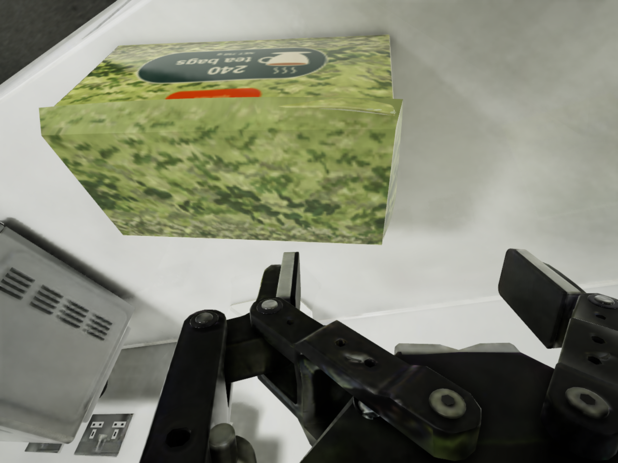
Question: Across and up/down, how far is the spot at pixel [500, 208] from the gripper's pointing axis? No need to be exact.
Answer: right 20 cm, down 7 cm

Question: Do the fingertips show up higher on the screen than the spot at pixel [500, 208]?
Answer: no

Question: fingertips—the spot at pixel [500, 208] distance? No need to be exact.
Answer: 34 cm

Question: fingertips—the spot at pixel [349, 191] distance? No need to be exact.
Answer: 11 cm

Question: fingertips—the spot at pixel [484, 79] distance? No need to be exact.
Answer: 25 cm

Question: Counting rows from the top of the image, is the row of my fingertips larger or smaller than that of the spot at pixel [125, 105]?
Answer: larger

